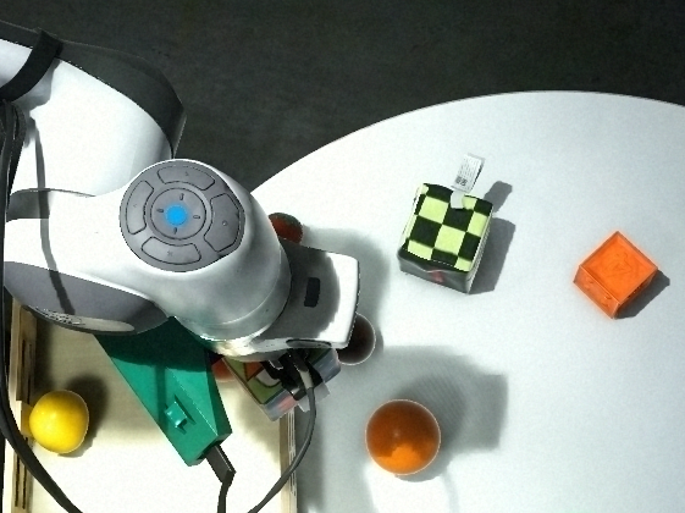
Question: Let me know the depth of the surface at (x=437, y=319). (in mm) Number only.
Answer: 1157

Question: Let me know the depth of the yellow fruit at pixel (x=50, y=415). (in mm) Number only.
Answer: 1097

Question: Let me know the depth of the orange fruit at pixel (x=416, y=440). (in mm) Number only.
Answer: 1052

